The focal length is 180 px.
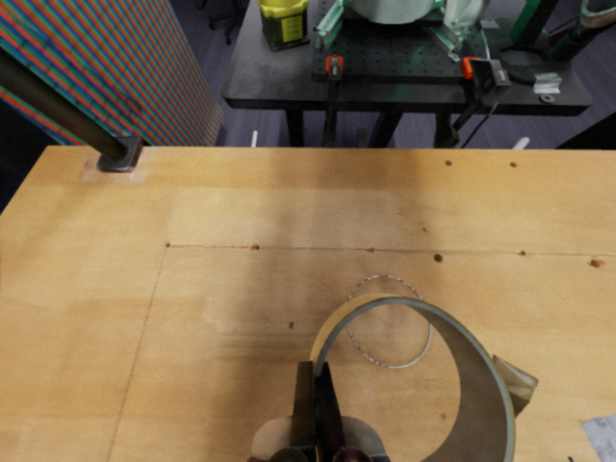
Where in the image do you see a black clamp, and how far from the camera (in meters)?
(334, 69), 0.252 meters

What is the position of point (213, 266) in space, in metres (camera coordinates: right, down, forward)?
(-0.103, 0.038, 0.194)

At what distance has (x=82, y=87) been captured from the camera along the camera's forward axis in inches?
20.41

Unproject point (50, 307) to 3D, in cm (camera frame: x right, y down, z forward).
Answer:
(-26.3, 7.8, 18.3)

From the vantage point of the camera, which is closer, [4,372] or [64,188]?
[4,372]

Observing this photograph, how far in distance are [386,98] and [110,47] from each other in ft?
2.968

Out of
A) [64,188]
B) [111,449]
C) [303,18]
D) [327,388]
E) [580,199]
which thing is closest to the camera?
[327,388]

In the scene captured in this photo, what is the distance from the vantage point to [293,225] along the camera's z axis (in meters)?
0.208

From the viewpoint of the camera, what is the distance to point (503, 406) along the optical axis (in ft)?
0.243

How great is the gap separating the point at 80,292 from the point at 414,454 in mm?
343

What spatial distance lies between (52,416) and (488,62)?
634mm

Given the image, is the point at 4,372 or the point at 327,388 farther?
the point at 4,372

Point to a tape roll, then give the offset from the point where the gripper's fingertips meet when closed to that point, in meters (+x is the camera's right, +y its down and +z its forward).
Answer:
(502,383), offset (0.080, -0.009, -0.011)

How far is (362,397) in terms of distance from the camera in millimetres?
153

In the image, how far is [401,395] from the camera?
0.501ft

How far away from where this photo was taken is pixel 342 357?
0.163 meters

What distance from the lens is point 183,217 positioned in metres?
0.215

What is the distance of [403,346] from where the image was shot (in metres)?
0.165

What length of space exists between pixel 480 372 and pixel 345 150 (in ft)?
0.786
